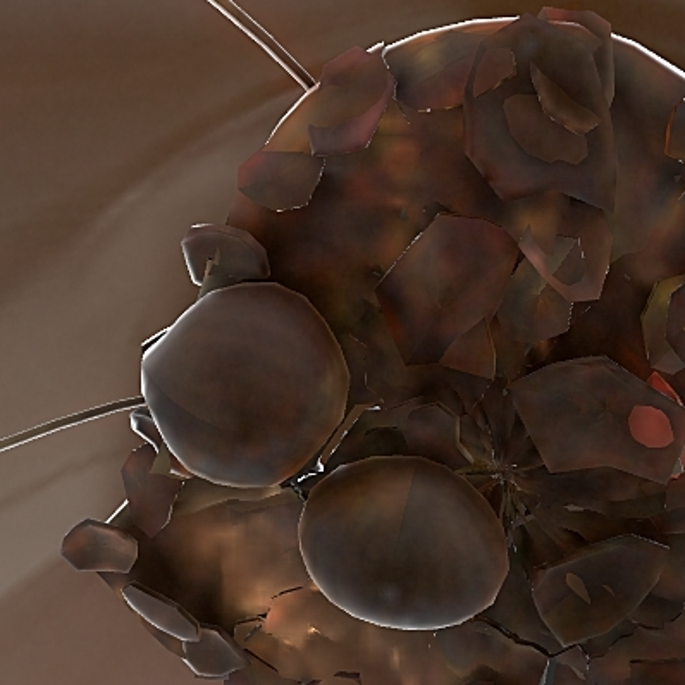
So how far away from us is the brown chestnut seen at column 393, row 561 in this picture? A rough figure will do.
11 cm
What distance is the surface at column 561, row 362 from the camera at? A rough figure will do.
11 cm
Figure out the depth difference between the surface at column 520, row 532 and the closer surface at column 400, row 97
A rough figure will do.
2 cm
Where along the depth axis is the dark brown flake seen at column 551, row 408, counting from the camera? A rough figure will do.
12 cm
